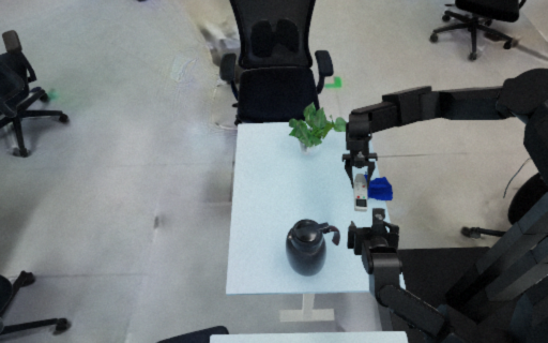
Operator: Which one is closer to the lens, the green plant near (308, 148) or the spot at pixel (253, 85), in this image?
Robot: The green plant near (308, 148)
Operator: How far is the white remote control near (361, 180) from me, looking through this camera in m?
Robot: 1.12 metres
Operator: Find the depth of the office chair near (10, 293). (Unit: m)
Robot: 1.56 metres
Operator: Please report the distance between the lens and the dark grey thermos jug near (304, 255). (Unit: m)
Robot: 1.11 metres
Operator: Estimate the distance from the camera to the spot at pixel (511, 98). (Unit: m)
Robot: 0.90 metres
